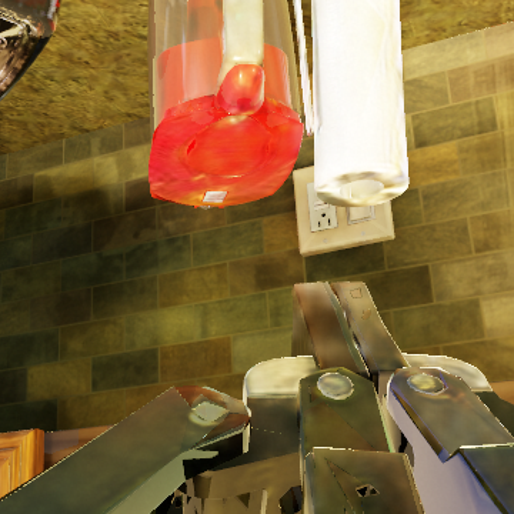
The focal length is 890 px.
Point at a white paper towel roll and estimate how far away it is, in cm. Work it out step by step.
Position in the image: (373, 56)
Edges: (314, 103), (403, 102)
Size in pixels = sqrt((403 - 314)^2 + (103 - 102)^2) = 89 px
Actual size: about 8.4 cm
Distance from the camera = focal length * actual size / size in pixels = 890 * 8.4 / 89 = 84.0 cm
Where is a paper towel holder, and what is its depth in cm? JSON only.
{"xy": [297, 2], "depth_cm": 87.9}
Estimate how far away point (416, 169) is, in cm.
107.0
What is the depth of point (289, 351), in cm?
106.3
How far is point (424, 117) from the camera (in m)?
1.09
